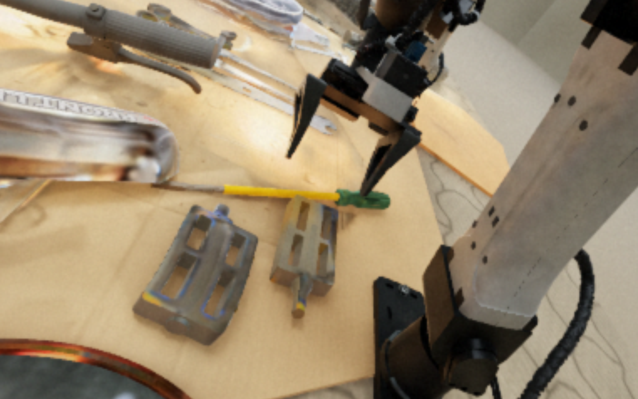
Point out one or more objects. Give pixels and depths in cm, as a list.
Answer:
- dark grey bicycle pedal (211,252): 34.2 cm

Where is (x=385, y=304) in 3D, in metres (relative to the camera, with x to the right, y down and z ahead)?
(0.078, 0.112, 0.419)

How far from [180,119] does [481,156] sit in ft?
2.533

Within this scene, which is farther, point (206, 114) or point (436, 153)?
point (436, 153)

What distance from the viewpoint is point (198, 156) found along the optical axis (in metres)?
0.447

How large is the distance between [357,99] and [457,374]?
254 millimetres

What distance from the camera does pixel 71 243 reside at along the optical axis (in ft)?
1.053

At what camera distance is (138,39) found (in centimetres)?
39.8

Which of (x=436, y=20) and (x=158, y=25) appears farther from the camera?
(x=158, y=25)

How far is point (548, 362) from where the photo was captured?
0.782 feet

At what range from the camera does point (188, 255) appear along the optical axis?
33.3 centimetres

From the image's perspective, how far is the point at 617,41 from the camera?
15.4cm

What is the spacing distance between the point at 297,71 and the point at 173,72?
32.6 centimetres

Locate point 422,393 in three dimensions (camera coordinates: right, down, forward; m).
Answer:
(0.094, 0.165, 0.337)

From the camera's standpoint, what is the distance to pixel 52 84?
0.417m

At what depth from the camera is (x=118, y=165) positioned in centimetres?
35.2

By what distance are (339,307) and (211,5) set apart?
26.31 inches

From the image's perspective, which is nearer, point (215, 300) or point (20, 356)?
point (20, 356)
